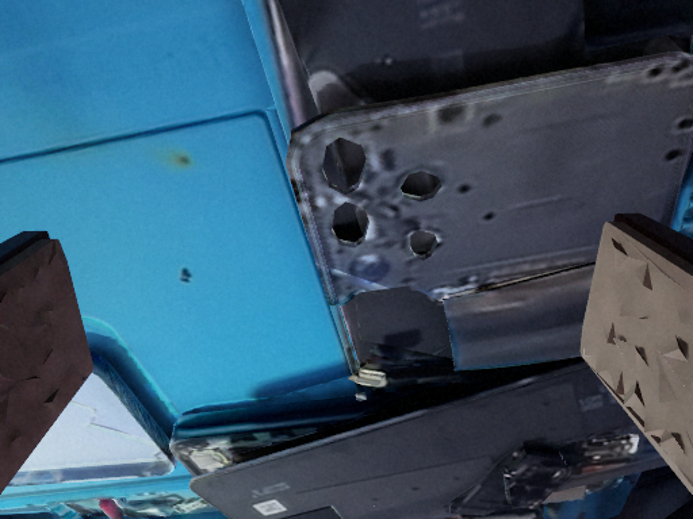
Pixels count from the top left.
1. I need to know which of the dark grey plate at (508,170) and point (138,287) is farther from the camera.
point (138,287)
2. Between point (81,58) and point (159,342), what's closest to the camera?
point (81,58)
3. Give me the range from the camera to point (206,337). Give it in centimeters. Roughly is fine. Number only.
15
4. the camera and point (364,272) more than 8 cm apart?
Yes.
